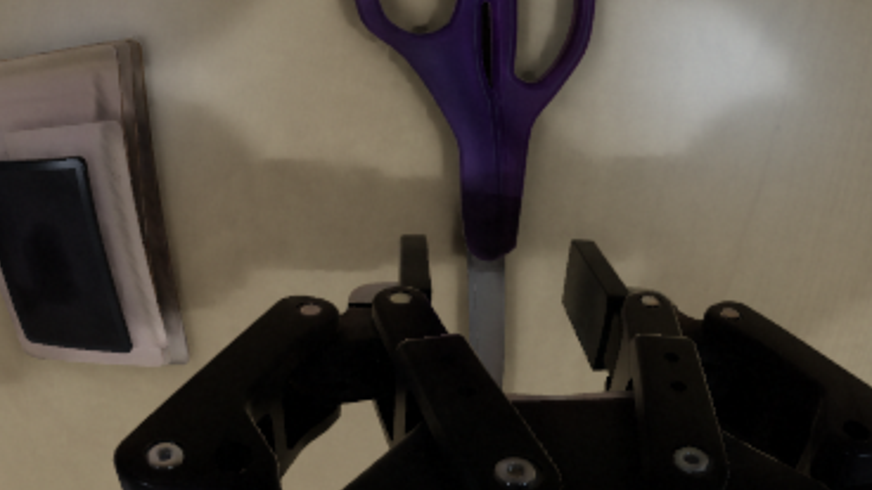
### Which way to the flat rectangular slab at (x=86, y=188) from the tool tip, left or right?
left

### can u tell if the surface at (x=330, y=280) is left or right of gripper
left

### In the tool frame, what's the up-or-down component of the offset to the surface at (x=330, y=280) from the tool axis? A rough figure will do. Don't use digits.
two centimetres down

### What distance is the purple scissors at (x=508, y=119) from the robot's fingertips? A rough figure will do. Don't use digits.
four centimetres

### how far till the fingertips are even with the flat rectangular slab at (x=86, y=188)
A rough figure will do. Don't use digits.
one centimetre

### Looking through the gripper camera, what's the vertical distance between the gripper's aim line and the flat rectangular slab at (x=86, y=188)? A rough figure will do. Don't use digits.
two centimetres up

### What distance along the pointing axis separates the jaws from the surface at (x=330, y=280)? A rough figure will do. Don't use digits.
three centimetres

